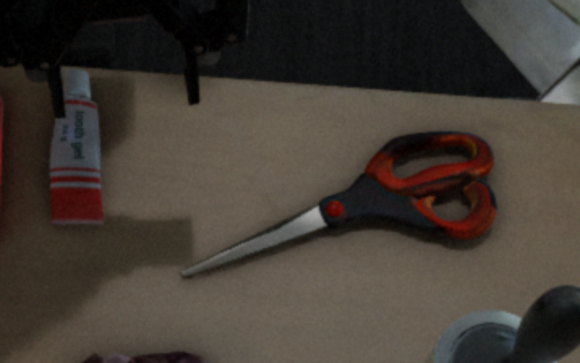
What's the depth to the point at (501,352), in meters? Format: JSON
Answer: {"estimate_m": 0.738}
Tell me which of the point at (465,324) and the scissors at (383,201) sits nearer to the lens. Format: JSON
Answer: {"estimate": "point at (465,324)"}
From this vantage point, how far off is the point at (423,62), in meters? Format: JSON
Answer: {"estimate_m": 1.815}
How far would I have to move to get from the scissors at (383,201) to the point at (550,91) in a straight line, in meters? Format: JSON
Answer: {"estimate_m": 0.382}
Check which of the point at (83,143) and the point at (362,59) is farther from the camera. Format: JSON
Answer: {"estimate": "point at (362,59)"}
